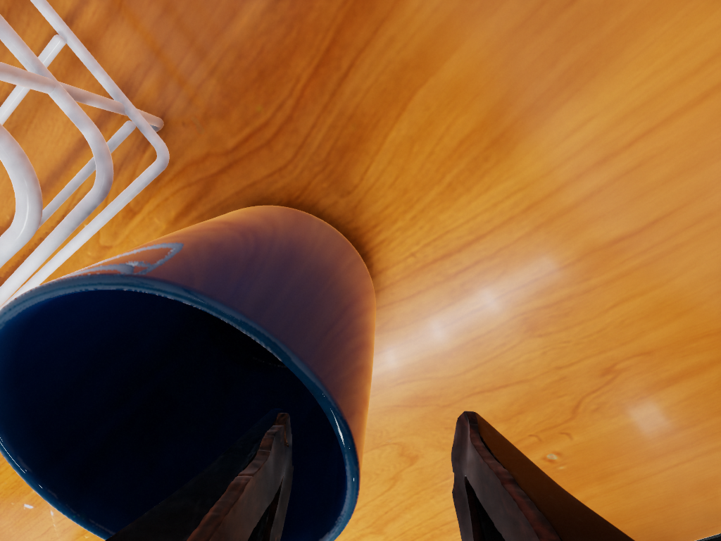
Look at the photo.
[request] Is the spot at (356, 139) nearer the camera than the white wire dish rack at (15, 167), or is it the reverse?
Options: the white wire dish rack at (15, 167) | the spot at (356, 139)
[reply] the white wire dish rack at (15, 167)
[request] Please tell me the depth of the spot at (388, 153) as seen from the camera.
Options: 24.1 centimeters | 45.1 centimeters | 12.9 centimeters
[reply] 12.9 centimeters
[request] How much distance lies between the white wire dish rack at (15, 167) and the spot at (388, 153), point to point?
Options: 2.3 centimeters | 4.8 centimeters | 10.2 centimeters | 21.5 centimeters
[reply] 10.2 centimeters
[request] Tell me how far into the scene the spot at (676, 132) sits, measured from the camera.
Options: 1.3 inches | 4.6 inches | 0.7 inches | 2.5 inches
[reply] 4.6 inches
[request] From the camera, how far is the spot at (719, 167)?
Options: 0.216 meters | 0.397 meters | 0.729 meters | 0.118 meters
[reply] 0.118 meters
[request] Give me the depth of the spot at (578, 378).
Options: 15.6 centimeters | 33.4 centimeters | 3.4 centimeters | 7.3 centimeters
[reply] 15.6 centimeters
